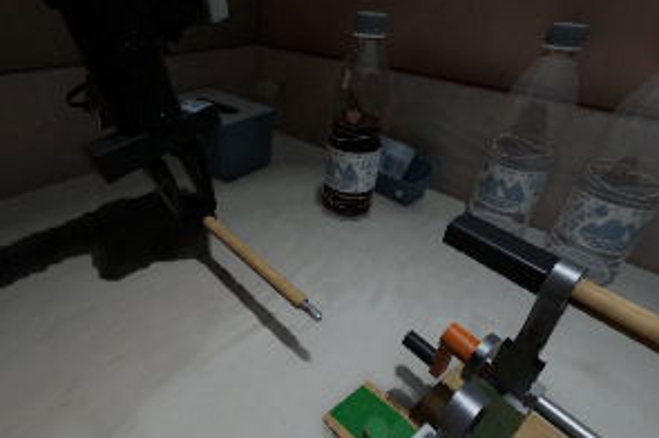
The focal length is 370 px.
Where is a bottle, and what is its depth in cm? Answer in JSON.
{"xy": [363, 110], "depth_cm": 39.1}
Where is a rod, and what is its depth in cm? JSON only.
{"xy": [269, 275], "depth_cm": 29.1}
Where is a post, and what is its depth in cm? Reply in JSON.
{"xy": [450, 434], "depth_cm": 13.2}
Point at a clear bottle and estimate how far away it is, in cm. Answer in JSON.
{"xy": [535, 132], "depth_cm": 37.1}
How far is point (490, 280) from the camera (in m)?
0.377
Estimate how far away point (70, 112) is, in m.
0.492
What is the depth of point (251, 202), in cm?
49.1
